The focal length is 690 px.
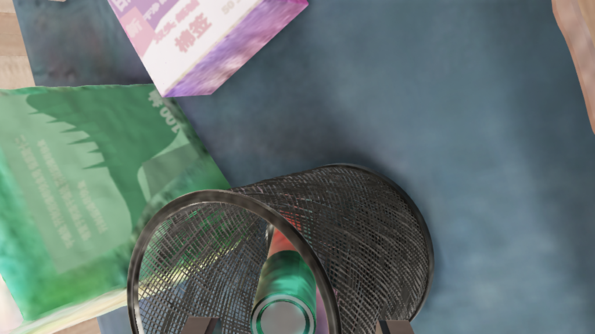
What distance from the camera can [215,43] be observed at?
0.288 meters

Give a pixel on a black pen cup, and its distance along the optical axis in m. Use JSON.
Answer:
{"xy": [383, 226], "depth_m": 0.256}

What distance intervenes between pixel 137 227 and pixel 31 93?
0.229 feet

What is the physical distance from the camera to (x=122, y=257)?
0.860 ft

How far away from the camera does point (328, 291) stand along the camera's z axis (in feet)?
0.669

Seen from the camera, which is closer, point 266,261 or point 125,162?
point 266,261

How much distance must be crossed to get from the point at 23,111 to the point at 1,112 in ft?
0.033

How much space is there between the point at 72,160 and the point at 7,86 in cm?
86.5

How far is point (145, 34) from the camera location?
307 mm

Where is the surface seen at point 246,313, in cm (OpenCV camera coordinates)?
(-2.2, 6.4, 29.8)

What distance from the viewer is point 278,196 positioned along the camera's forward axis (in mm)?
229

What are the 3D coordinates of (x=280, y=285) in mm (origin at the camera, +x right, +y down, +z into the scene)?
(-5, 31, 182)

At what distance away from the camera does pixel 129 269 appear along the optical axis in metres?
0.244

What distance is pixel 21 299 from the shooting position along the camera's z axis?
8.78 inches

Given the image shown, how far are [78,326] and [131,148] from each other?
0.879 m

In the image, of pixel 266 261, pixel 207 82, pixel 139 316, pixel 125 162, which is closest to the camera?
pixel 266 261

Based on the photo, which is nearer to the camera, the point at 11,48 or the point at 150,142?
the point at 150,142

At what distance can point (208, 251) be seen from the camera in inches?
11.13
